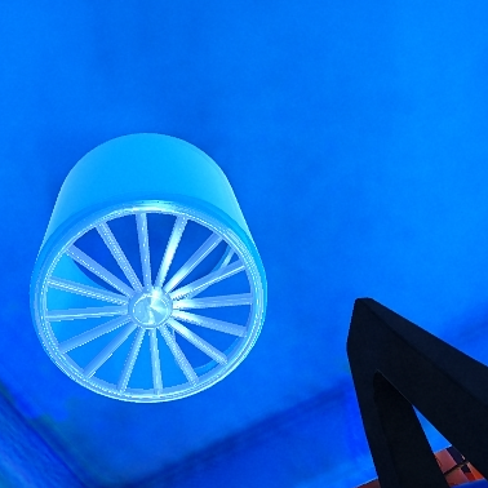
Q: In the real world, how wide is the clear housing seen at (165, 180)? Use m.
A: 0.052 m
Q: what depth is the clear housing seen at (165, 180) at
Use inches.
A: 5.2 in
